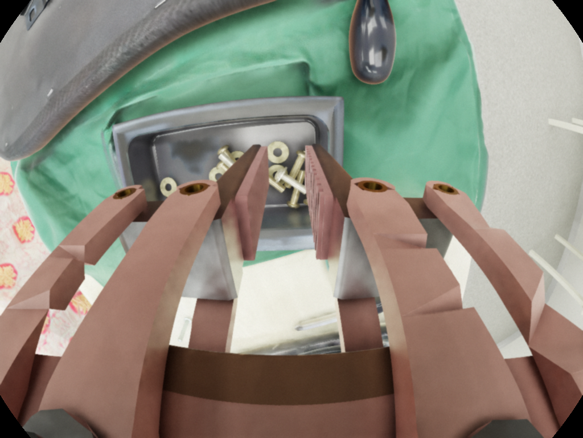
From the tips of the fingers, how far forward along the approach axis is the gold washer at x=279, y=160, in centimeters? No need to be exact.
7 cm

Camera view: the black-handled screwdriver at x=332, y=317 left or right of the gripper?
right

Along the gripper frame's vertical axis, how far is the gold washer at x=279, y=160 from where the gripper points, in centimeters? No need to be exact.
2 cm down

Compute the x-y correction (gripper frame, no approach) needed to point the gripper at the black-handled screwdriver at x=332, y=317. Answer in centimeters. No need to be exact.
5 cm to the right, 19 cm down

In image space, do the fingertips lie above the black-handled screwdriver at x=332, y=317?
yes

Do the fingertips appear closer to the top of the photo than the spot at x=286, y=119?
no

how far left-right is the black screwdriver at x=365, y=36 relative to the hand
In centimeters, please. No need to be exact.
5 cm to the right

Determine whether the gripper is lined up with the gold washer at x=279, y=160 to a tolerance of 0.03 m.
yes

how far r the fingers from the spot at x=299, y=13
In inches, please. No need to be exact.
5 in

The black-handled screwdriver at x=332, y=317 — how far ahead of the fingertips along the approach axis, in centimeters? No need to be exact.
6 cm

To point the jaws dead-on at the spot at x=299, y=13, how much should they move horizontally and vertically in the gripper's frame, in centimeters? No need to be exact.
1 cm to the right, 10 cm up

